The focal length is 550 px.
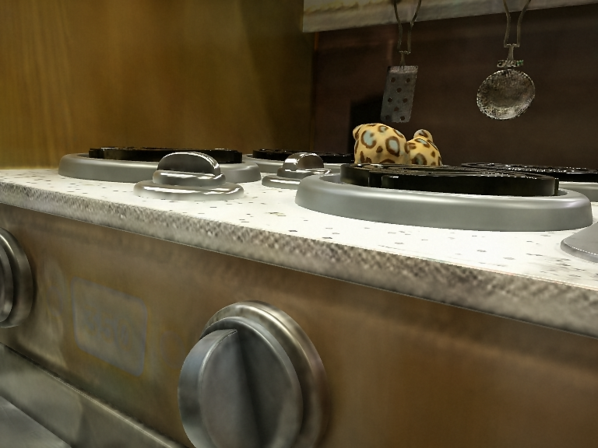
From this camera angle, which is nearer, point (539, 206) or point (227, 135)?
point (539, 206)

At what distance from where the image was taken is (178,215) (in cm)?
21.1

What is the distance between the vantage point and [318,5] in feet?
1.94

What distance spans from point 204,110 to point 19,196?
0.813 ft

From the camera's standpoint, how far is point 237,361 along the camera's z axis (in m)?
0.18

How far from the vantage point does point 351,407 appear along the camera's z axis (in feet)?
0.57

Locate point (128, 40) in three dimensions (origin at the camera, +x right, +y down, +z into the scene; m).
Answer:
(-0.136, -0.146, 0.439)

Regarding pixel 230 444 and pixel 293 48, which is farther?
pixel 293 48

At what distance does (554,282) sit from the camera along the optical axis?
0.13 meters

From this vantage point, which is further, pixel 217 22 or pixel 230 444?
pixel 217 22

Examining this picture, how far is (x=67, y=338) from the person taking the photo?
27.9 centimetres

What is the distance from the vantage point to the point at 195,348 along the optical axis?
0.584 ft

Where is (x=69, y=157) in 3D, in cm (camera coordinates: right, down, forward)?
(-14.3, -4.2, 34.6)

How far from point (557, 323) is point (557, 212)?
0.298 ft

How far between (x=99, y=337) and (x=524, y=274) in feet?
0.65

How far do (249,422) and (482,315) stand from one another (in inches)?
3.27

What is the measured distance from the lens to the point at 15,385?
1.060ft
